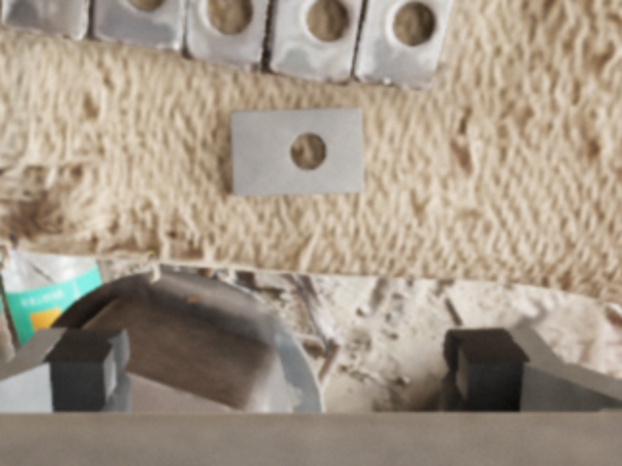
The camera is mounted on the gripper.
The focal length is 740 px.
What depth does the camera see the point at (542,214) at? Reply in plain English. Its depth is about 222 mm.
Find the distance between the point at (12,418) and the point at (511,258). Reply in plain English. roughly 177 mm
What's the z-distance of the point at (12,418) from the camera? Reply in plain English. I'd say 76 mm.
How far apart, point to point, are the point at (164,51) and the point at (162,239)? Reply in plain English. Estimated: 56 mm.
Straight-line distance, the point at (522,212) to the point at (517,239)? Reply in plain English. I get 9 mm.
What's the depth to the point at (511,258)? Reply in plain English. 228 mm.
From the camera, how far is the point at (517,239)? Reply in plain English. Depth: 225 mm.
